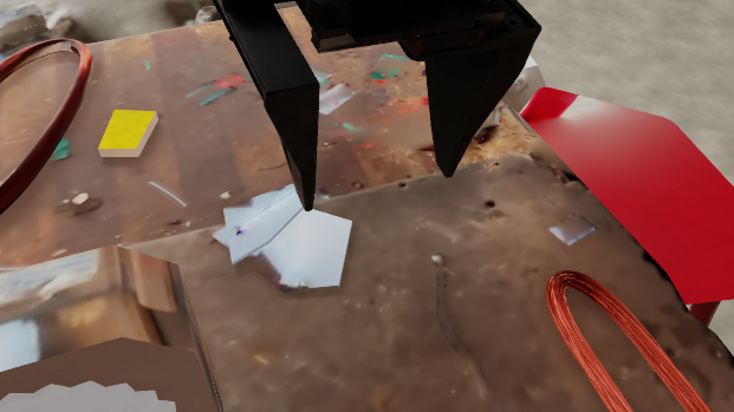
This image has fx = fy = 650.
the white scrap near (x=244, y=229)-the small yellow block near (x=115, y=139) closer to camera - The white scrap
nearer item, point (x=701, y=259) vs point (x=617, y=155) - Point (x=701, y=259)
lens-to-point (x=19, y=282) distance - 26.7 centimeters
